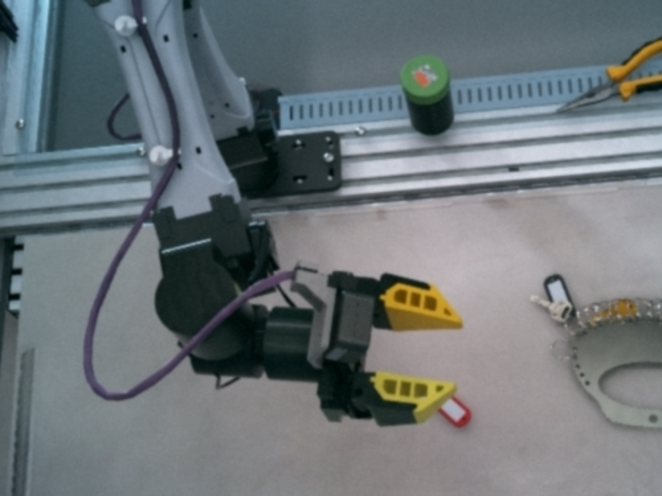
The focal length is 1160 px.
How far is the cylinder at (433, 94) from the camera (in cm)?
123.6
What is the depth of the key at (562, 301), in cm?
124.7
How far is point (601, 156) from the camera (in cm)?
126.1
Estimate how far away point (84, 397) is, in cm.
120.6
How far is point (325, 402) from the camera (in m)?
0.861
